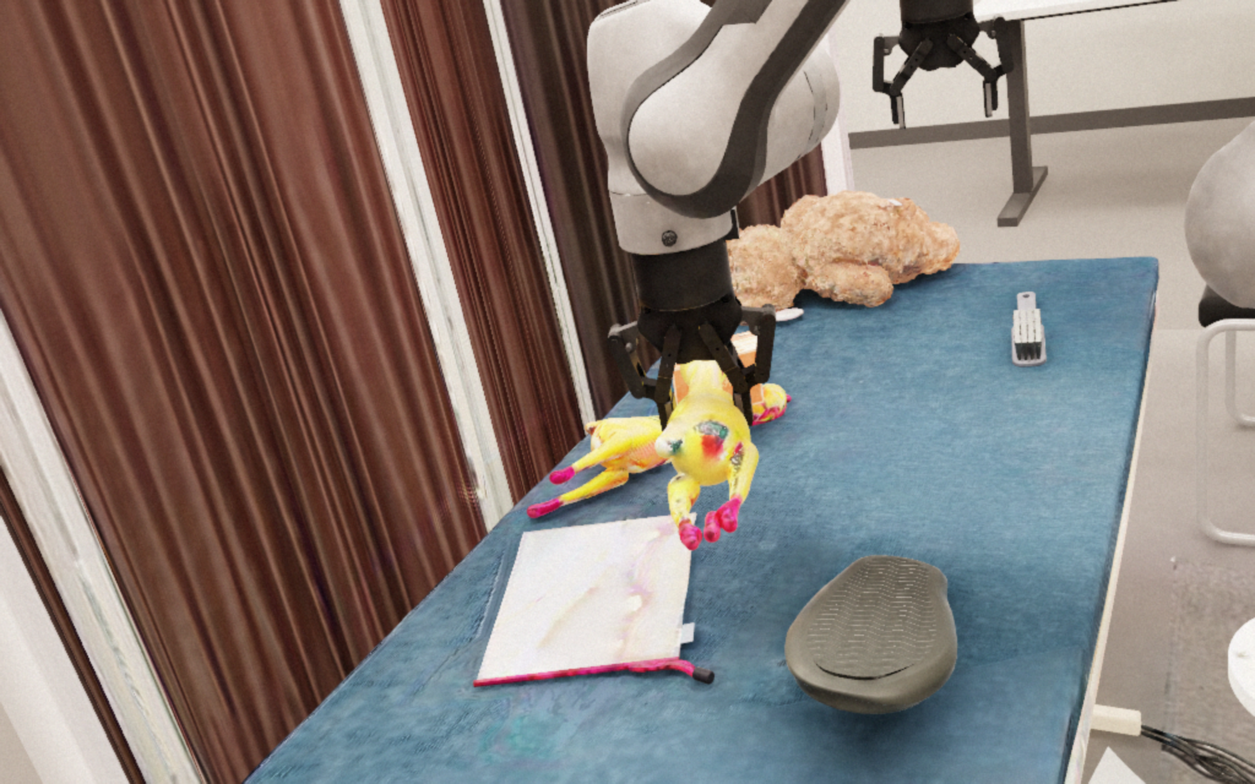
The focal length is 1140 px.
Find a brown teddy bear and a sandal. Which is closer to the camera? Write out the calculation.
Brown teddy bear: pixel (804, 250), depth ~ 160.0 cm
Sandal: pixel (851, 627), depth ~ 80.6 cm
Comparison: 80.6 < 160.0
Closer to the camera: sandal
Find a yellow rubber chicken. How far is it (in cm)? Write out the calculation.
Location: (693, 433)
Edge pixels: (671, 460), (749, 441)
Span in pixels = sqrt((749 - 671)**2 + (460 - 441)**2) = 80 px
Physical span ~ 6.3 cm
Distance from the camera = focal length * physical span / span in pixels = 1140 * 6.3 / 80 = 89.8 cm
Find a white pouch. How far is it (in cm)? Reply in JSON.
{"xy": [629, 620], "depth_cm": 100.6}
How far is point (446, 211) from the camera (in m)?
1.432
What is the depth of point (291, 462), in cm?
120.6
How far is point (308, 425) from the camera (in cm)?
122.4
